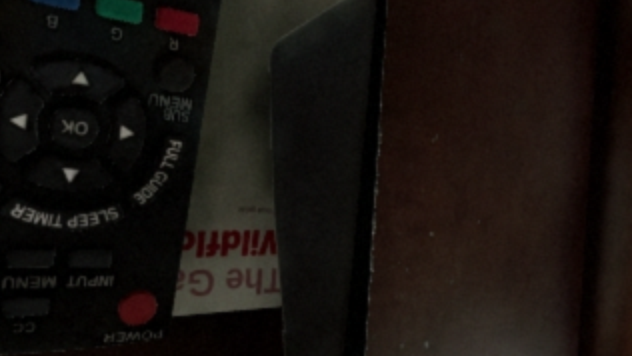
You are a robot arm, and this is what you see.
(1) Give the depth of the dark grey remote @ (313, 189) relative to the camera. Round it.
Solution: 0.12 m
(2) What's the depth to the black remote @ (13, 53)? Round it.
Solution: 0.10 m
(3) the depth at pixel (173, 23)? Round it.
Solution: 0.10 m
(4) what is distance of pixel (325, 3) to the camera
Round it.
Solution: 0.14 m
(5) Looking at this photo, is pixel (347, 211) farther from the camera than pixel (265, 277)? Write 1 for yes and 0 for no.
Solution: 0
